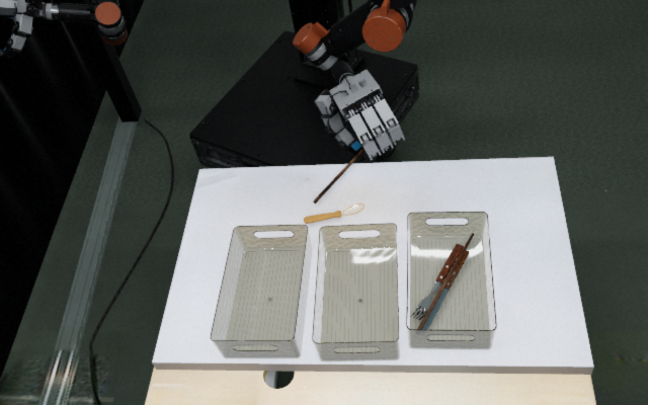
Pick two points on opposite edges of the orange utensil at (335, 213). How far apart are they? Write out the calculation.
True span: about 13.0 cm
Opposite edges: (304, 221), (364, 206)
Span in the image = sqrt((364 - 304)^2 + (221 - 206)^2) = 62 px
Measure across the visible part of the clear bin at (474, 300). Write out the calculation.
True span: about 15.9 cm
Opposite edges: (407, 280), (493, 280)
Span in the image = 493 - 407 = 86 px
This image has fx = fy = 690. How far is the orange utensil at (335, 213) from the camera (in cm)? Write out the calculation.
Distance = focal length * true span / span in the image = 690 * 13.0 / 62 = 144.7 cm
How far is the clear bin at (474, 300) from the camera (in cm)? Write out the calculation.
Distance = focal length * true span / span in the image = 690 * 15.9 / 86 = 127.6 cm
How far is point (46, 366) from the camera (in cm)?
212.0
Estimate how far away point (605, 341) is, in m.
1.933
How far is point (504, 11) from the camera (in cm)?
294.8
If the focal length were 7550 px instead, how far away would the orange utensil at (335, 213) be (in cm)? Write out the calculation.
Distance = focal length * true span / span in the image = 7550 * 13.0 / 62 = 1583.1 cm
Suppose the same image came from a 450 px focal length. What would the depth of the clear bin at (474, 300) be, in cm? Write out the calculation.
Distance = focal length * true span / span in the image = 450 * 15.9 / 86 = 83.2 cm
